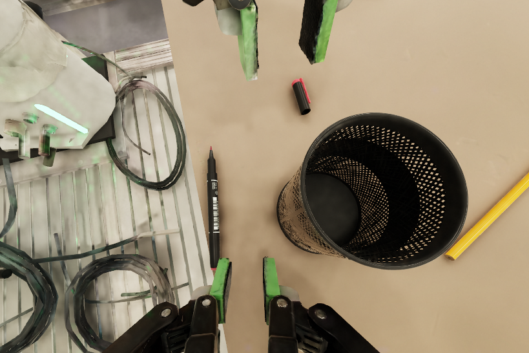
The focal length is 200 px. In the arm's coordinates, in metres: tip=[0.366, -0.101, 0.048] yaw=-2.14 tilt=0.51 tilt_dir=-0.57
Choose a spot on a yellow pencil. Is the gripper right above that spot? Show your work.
Yellow pencil: pixel (456, 249)
Going straight down, the gripper lands at: (248, 263)
Error right in the picture ≈ 0.190 m
Error up in the picture ≈ 0.016 m
Picture right, in the arm's axes = (cos(yaw), sin(yaw)) = (cos(-2.14), sin(-2.14)) = (-0.539, -0.842)
Picture up, in the arm's axes = (-sin(yaw), cos(yaw)) = (0.842, -0.539)
Move = error right · picture right + error up · picture up = 0.190 · (-0.539, -0.842) + 0.016 · (0.842, -0.539) = (-0.089, -0.169) m
New position = tip + move = (0.366, -0.101) + (-0.089, -0.169) = (0.277, -0.270) m
Distance to move = √((-0.089)² + (-0.169)²) = 0.191 m
Lined up (within 0.02 m)? 0.191 ≥ 0.02, so no
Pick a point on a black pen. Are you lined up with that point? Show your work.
Black pen: pixel (214, 225)
Going straight down, the gripper lands at: (248, 263)
Error right in the picture ≈ -0.032 m
Error up in the picture ≈ 0.035 m
Picture right, in the arm's axes = (cos(yaw), sin(yaw)) = (cos(-2.14), sin(-2.14)) = (-0.539, -0.842)
Picture up, in the arm's axes = (-sin(yaw), cos(yaw)) = (0.842, -0.539)
Move = error right · picture right + error up · picture up = -0.032 · (-0.539, -0.842) + 0.035 · (0.842, -0.539) = (0.047, 0.008) m
New position = tip + move = (0.366, -0.101) + (0.047, 0.008) = (0.413, -0.093) m
Distance to move = √(0.047² + 0.008²) = 0.048 m
Lined up (within 0.02 m)? 0.048 ≥ 0.02, so no
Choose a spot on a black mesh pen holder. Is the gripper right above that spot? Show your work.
Black mesh pen holder: pixel (316, 207)
Going straight down, the gripper lands at: (248, 263)
Error right in the picture ≈ 0.067 m
Error up in the picture ≈ 0.055 m
Picture right, in the arm's axes = (cos(yaw), sin(yaw)) = (cos(-2.14), sin(-2.14)) = (-0.539, -0.842)
Picture up, in the arm's axes = (-sin(yaw), cos(yaw)) = (0.842, -0.539)
Move = error right · picture right + error up · picture up = 0.067 · (-0.539, -0.842) + 0.055 · (0.842, -0.539) = (0.010, -0.086) m
New position = tip + move = (0.366, -0.101) + (0.010, -0.086) = (0.376, -0.187) m
Distance to move = √(0.010² + (-0.086)²) = 0.087 m
Lined up (within 0.02 m)? 0.087 ≥ 0.02, so no
